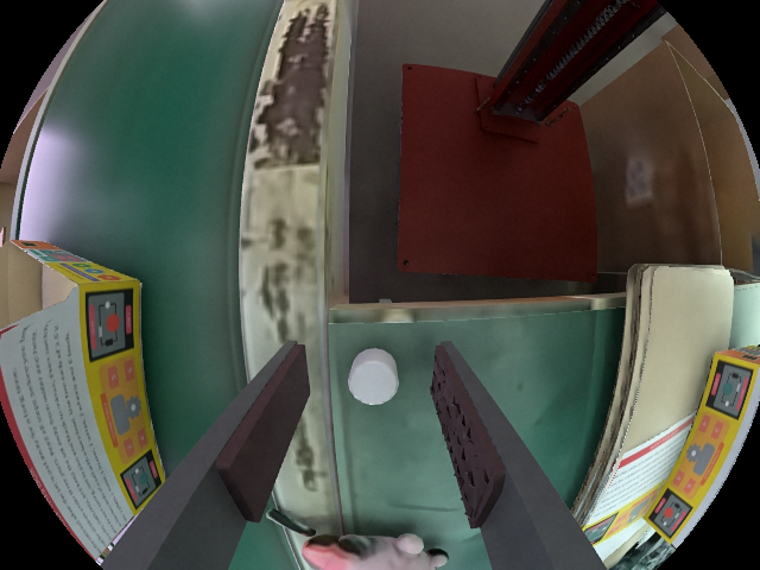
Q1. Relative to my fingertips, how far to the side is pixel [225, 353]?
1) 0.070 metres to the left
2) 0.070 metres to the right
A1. 1) 0.070 metres to the left

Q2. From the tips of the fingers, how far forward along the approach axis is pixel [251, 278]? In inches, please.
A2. 0.8 inches.

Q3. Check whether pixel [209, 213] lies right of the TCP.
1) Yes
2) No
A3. 2) No

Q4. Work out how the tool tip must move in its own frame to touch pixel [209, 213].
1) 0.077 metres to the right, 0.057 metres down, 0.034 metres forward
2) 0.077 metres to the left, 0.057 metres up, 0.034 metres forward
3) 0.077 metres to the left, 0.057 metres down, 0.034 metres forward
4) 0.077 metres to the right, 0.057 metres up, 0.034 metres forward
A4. 2) 0.077 metres to the left, 0.057 metres up, 0.034 metres forward

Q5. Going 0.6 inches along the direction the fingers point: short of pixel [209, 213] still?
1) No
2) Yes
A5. 2) Yes

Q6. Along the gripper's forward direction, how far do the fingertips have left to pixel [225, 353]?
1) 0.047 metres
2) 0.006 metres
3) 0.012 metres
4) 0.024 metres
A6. 4) 0.024 metres

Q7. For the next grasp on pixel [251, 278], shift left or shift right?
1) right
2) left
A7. 2) left

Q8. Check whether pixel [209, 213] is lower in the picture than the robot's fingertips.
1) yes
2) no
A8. 2) no

